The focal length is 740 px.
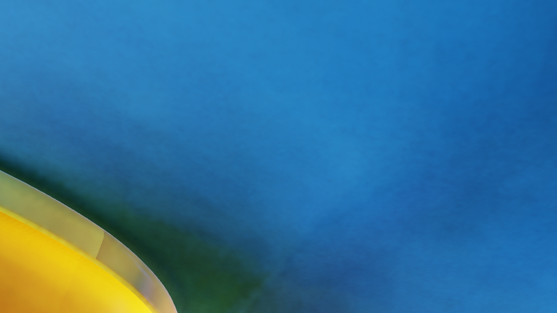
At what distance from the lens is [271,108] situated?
0.153 meters

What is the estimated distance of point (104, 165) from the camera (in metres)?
0.179

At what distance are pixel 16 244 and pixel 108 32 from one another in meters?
0.072

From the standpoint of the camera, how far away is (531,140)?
15.0cm

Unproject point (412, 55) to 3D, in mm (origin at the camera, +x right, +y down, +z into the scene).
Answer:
(24, -18, 136)

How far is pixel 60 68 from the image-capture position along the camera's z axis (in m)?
0.153

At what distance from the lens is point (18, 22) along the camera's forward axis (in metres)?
0.144

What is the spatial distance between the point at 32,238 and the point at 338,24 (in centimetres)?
10.3

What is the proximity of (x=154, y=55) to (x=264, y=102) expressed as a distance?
24 millimetres

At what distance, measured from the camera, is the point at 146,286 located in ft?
0.684

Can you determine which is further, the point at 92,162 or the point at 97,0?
the point at 92,162

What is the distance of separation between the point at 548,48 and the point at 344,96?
0.128 ft

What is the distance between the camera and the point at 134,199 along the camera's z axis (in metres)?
0.189

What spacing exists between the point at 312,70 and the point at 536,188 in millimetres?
58

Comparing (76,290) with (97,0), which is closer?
(97,0)

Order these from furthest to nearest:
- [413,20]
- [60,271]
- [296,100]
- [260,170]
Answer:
[60,271], [260,170], [296,100], [413,20]

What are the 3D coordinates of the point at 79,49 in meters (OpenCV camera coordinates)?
(-0.040, -0.021, 0.147)

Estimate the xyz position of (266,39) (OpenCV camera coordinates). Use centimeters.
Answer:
(-0.2, -2.2, 13.8)

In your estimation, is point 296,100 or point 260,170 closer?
point 296,100

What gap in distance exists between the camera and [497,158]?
6.12 inches

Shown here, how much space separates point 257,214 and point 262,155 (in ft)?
0.079

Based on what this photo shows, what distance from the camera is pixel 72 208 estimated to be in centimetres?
19.7

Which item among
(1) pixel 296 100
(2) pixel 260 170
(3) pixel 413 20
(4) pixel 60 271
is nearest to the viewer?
(3) pixel 413 20
